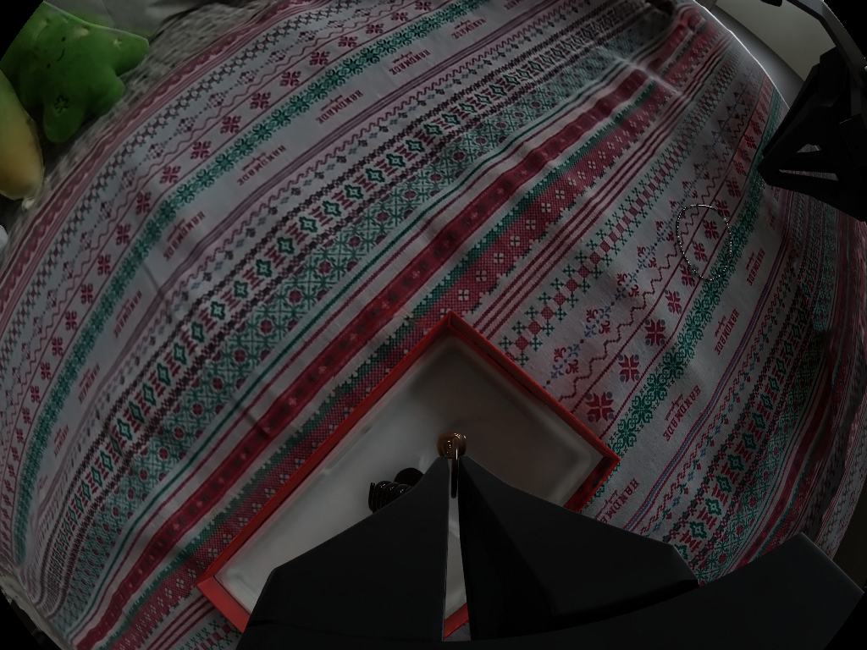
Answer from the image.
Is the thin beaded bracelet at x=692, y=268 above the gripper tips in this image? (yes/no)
Yes.
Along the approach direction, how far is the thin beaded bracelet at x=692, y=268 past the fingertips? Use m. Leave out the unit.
0.109
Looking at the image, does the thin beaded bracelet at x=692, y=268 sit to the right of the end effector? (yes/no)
Yes.
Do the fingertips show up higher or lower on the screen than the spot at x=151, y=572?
Higher.
